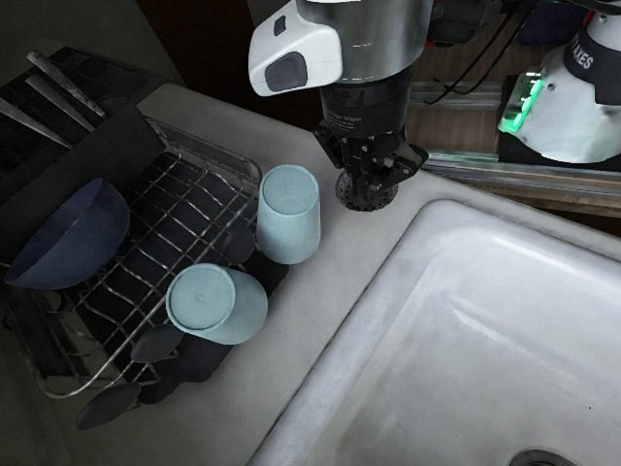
So how far away from us is the surface at x=357, y=132 in this picture?
a. 354 mm
b. 224 mm
b
Is it the surface at x=96, y=400 or the dish rack cutlery holder at x=108, y=147 that's closer to the camera?
a. the surface at x=96, y=400
b. the dish rack cutlery holder at x=108, y=147
a
How far into the scene is the blue bowl at x=80, y=259, counting from the camera?
a. 179 mm
b. 291 mm
c. 110 mm
b
